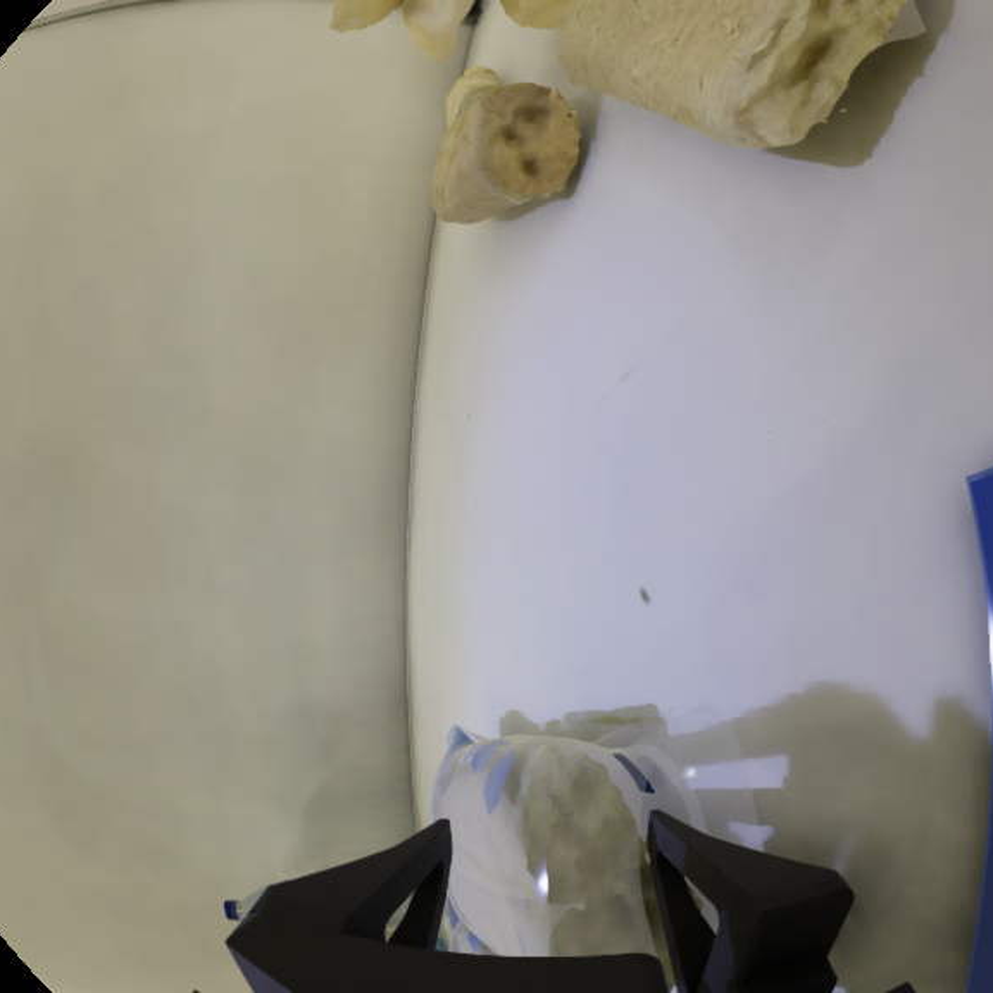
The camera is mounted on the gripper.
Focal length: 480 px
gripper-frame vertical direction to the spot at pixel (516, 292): up
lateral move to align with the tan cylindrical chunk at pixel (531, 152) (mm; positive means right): -8
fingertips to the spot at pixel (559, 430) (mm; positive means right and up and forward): [+5, +136, +91]
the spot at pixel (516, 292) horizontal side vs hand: left
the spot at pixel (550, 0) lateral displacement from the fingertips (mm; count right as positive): +1
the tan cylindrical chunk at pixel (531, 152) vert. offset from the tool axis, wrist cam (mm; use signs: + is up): +267
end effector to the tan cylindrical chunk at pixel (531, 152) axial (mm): 59
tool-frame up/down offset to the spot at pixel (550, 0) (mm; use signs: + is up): +362
